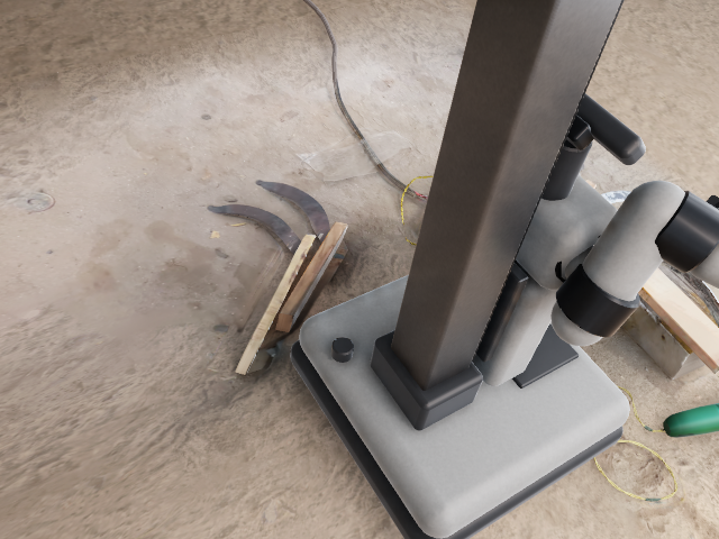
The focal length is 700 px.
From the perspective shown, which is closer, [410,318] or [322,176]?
[410,318]

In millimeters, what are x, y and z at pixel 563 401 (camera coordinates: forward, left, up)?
(1266, -370, -239)

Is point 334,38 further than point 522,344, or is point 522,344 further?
point 334,38

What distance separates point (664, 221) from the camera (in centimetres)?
85.2

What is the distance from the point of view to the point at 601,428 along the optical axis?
1.256m

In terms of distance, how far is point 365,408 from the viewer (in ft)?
4.007

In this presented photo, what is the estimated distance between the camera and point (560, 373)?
4.282 ft

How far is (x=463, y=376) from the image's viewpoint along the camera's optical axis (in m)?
1.177

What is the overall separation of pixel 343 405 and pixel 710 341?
0.819 meters

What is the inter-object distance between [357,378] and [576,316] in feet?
1.484

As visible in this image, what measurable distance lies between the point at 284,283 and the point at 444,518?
2.053ft

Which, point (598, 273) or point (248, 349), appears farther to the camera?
point (248, 349)

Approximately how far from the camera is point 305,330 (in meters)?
1.326

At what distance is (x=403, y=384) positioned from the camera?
1167 millimetres

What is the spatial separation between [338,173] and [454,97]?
3.567 feet

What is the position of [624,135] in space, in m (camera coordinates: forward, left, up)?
(0.851, -0.323, 0.164)

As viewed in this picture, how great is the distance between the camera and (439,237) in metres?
0.938
